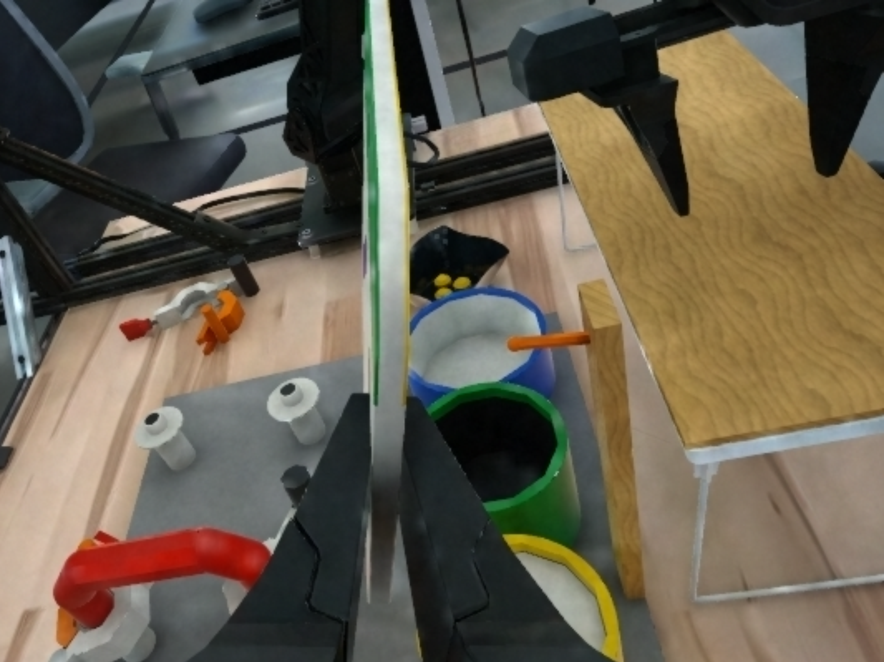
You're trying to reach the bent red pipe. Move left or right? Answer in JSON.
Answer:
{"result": "left"}
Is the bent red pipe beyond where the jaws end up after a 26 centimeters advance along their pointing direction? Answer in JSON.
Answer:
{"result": false}
